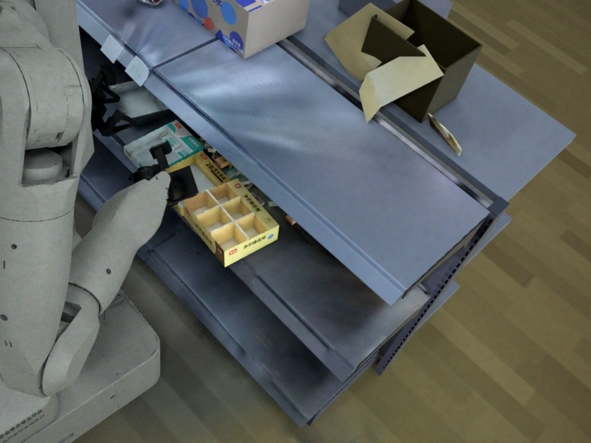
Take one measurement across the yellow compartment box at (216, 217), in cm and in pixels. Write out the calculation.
True size ≈ 14.2 cm
Edges: (197, 213), (253, 225)
Size in the image = √((253 − 197)² + (225 − 213)²) = 57 px
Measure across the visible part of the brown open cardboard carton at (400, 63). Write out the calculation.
True size ≈ 33.4 cm
Edges: (323, 36), (462, 86)
Size in the image = √((462 − 323)² + (86 − 36)²) = 148 px
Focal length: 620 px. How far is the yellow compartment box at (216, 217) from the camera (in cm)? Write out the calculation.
Depth = focal length × true size / size in the image = 620 × 14.2 / 57 = 154.5 cm
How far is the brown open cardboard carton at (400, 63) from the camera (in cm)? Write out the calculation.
Depth = focal length × true size / size in the image = 620 × 33.4 / 148 = 139.9 cm
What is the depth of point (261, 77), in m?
1.353
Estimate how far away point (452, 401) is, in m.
1.884
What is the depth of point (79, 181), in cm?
197.2
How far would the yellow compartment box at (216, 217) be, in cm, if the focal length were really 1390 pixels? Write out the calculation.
Depth = focal length × true size / size in the image = 1390 × 14.2 / 57 = 346.3 cm
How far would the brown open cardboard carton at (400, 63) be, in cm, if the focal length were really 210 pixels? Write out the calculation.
Depth = focal length × true size / size in the image = 210 × 33.4 / 148 = 47.4 cm
